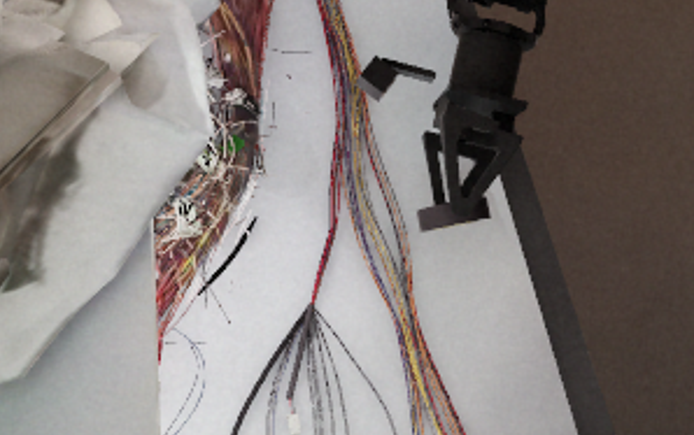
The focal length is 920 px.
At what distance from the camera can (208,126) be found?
57.3cm

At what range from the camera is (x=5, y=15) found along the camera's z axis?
61.0 cm

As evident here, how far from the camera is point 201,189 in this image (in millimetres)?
986

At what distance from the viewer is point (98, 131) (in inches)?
22.53

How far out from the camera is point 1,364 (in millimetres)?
474

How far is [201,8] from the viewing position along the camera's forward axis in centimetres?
66.7

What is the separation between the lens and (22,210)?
20.99 inches
